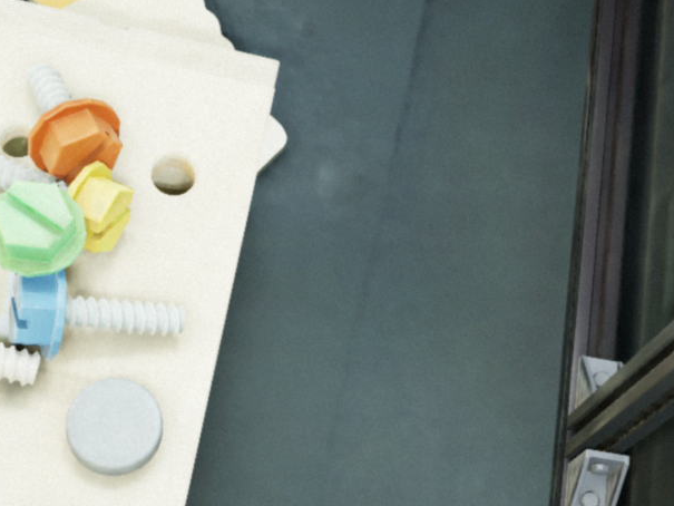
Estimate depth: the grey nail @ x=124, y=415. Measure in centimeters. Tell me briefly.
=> About 51.6 centimetres.
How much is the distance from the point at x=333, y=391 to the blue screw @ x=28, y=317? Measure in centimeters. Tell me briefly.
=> About 20.0 centimetres apart.
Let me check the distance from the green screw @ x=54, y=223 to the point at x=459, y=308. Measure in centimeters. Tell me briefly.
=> Approximately 24.9 centimetres.
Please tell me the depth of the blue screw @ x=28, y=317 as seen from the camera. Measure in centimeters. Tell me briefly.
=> About 50.4 centimetres.
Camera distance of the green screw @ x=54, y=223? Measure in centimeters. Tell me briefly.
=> It's roughly 49.8 centimetres from the lens.
